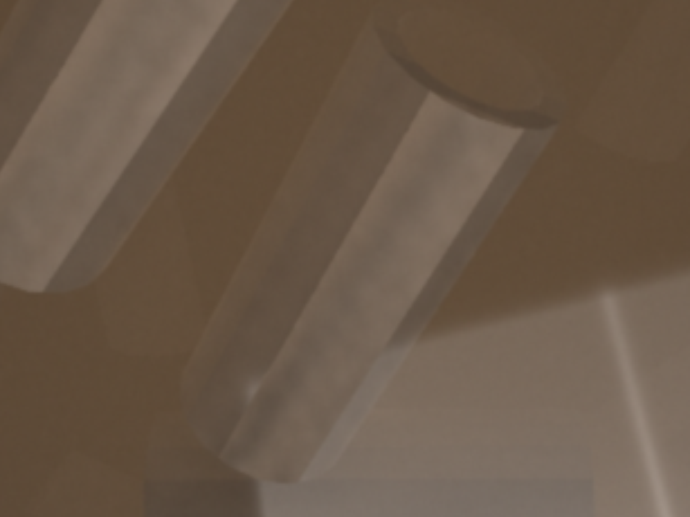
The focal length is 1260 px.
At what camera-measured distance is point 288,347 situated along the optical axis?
106 mm

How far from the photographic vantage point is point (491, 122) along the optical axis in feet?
0.298

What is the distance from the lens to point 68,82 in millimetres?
90

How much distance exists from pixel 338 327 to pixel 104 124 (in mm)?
26

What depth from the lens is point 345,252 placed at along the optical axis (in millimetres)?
100

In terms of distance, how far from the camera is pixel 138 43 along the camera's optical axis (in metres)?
0.087

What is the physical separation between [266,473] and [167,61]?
43mm

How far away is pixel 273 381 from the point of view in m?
0.109

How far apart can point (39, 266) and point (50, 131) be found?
0.013m

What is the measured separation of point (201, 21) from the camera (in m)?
0.086

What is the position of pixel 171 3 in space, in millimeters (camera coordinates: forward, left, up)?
(85, 12, 17)

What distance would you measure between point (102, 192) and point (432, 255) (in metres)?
0.026

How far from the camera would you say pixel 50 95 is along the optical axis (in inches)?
3.58

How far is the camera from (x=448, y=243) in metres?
0.099

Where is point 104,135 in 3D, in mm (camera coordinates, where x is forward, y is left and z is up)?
(92, 18, 9)

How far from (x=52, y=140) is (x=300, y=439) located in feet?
0.119

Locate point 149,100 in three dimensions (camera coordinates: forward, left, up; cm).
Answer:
(9.0, 1.4, 1.1)
